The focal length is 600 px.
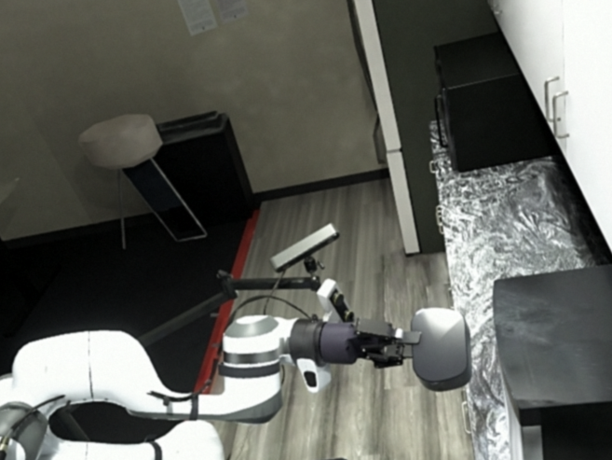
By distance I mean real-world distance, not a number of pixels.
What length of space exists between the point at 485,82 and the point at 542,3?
2.481 feet

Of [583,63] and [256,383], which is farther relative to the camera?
[583,63]

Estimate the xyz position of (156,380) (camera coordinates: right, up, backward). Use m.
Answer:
(-0.241, -0.242, -0.953)

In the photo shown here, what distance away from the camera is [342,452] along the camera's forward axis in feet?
7.74

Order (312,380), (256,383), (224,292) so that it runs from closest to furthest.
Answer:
(256,383)
(312,380)
(224,292)

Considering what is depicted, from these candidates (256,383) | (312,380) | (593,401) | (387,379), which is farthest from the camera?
(387,379)

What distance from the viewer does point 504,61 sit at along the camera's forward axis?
2.20m

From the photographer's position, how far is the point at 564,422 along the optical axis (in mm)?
895

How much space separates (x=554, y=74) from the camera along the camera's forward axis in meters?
1.34

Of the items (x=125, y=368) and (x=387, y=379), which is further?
(x=387, y=379)

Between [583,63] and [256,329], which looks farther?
[583,63]

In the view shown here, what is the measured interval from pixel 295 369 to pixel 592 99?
205.9 cm

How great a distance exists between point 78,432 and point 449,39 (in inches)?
83.21

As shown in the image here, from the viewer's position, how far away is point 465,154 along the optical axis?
2.27 meters

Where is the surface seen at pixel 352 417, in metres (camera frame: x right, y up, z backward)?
(0.198, -0.799, -2.488)

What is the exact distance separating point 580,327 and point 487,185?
4.172ft

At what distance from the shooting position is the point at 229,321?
106.3 centimetres

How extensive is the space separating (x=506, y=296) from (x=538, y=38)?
717 millimetres

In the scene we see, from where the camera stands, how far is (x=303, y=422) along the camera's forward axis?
100.03 inches

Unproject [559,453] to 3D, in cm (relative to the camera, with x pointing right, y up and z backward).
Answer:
(41.4, -36.5, -94.0)

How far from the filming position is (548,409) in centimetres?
88.3

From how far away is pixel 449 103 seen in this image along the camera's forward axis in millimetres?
2168

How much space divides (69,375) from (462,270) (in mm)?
1275
